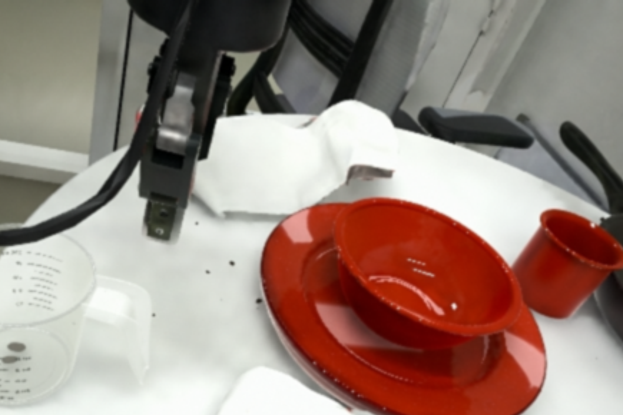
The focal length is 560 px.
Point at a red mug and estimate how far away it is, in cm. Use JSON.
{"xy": [560, 251], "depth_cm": 54.9}
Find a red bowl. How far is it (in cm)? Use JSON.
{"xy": [420, 305], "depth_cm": 50.7}
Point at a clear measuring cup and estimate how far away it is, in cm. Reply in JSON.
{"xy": [2, 351], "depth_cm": 30.3}
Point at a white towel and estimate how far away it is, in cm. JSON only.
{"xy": [298, 159], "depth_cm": 61.9}
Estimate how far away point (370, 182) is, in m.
0.697
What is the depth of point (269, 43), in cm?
25.7
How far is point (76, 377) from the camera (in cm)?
37.6
